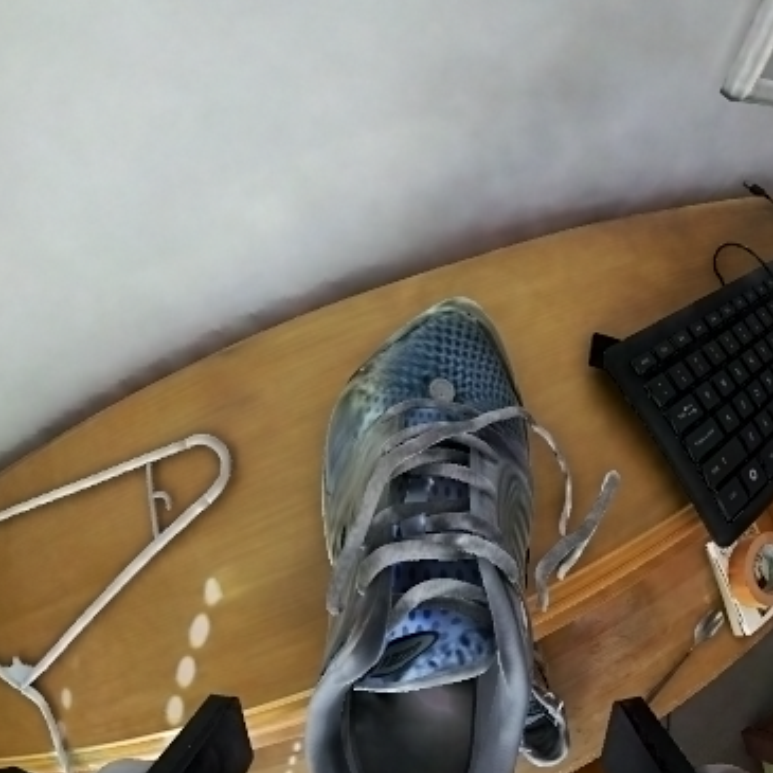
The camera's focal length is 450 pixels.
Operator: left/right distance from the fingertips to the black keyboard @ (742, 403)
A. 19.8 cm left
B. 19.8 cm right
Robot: B
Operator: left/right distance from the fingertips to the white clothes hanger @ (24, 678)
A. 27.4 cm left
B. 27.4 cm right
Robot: A
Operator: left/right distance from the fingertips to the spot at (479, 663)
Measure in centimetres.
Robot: 1.5 cm right
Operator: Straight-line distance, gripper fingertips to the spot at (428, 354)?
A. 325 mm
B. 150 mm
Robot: B
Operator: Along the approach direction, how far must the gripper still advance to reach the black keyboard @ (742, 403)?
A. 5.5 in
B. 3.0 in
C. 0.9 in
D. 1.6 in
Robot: A
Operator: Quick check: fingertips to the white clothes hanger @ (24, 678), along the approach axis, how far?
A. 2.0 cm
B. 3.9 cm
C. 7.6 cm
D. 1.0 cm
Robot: C
